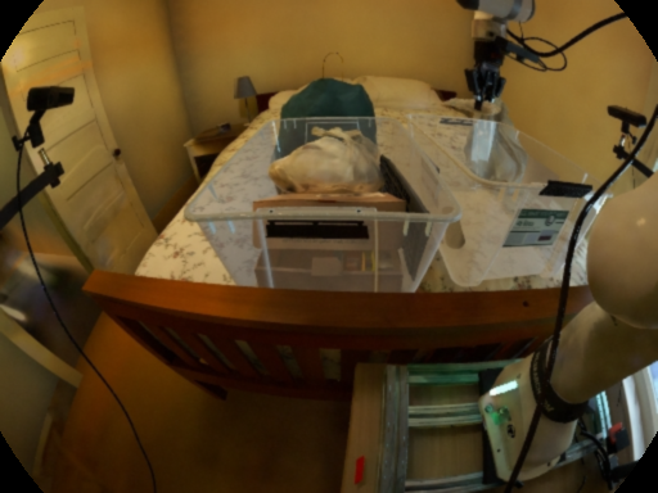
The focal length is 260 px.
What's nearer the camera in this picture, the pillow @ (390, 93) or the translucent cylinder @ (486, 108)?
translucent cylinder

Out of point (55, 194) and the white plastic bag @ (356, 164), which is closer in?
white plastic bag @ (356, 164)

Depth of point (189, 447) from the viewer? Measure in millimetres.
833

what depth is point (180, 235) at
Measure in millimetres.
706

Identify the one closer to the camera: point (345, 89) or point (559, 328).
point (559, 328)

